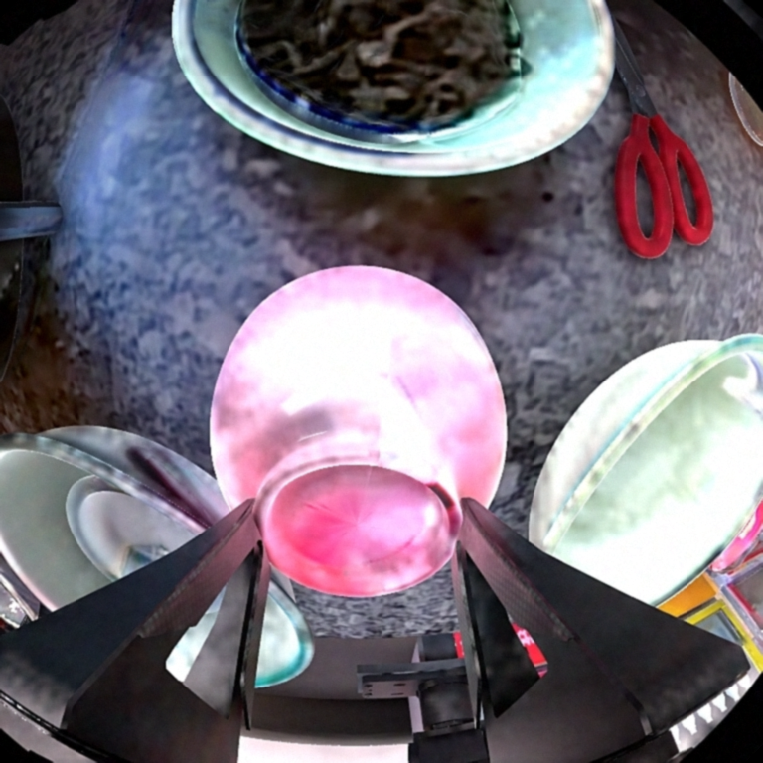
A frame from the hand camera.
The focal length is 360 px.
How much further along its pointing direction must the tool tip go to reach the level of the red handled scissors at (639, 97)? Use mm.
110 millimeters.
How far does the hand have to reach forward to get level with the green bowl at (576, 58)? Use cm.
7.6 centimeters along the approach axis.
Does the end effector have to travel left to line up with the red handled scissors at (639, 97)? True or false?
False
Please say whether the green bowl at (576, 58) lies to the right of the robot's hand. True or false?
True
